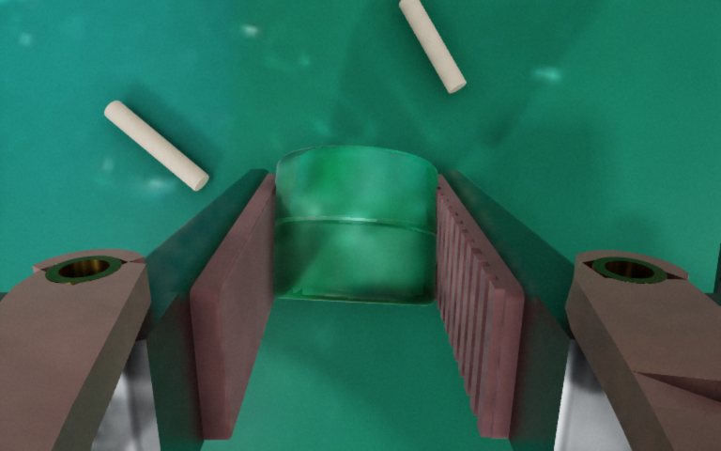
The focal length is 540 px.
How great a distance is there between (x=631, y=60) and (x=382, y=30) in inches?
2.63

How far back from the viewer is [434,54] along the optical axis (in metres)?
0.136

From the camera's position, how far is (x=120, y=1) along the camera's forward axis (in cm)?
14.1

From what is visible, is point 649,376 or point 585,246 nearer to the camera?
point 649,376

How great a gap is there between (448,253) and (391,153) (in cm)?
2.0

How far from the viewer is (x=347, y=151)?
90 millimetres

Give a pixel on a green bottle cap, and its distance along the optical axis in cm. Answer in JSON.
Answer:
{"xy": [342, 220], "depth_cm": 8.9}

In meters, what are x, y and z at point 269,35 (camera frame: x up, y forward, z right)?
(0.050, 0.141, -0.024)

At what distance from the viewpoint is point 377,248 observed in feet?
0.289

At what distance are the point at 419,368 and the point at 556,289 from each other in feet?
0.275

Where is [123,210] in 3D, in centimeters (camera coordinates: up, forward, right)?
(0.4, 13.6, -6.0)

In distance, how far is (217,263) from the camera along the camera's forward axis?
0.207ft

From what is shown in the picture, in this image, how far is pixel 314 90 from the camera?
14.0 cm

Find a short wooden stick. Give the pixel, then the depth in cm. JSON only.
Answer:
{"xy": [176, 165], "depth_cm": 13.1}

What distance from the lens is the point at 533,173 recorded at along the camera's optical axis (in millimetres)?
139

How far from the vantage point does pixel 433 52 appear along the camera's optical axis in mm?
136

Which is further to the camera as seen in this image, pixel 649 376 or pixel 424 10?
pixel 424 10

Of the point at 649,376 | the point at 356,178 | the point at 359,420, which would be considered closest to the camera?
the point at 649,376
